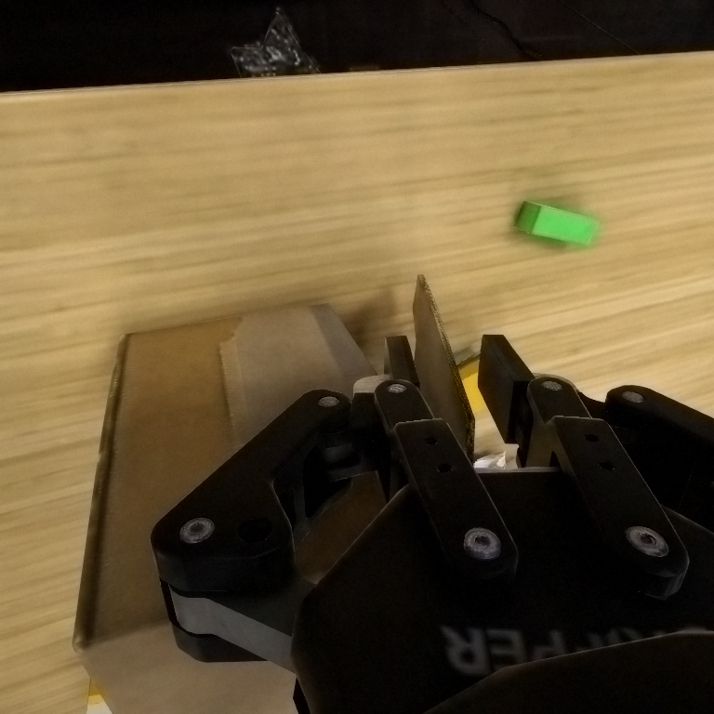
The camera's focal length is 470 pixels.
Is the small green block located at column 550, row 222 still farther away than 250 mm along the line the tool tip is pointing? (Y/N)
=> N
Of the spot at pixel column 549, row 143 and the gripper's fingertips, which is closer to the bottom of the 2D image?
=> the gripper's fingertips
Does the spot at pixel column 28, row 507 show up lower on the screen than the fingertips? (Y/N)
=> Y
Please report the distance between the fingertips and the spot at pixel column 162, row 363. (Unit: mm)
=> 122 mm
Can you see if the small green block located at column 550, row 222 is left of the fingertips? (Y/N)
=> N
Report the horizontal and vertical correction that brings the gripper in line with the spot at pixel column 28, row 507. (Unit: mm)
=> left: 214 mm, down: 115 mm
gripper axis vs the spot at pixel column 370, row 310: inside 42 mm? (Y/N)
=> Y
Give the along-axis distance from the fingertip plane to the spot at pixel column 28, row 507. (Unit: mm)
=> 52 mm
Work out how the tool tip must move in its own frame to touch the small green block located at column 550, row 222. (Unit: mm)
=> right: 82 mm, up: 29 mm, forward: 124 mm
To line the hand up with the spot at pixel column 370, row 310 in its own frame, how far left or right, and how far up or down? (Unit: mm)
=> left: 22 mm, down: 19 mm
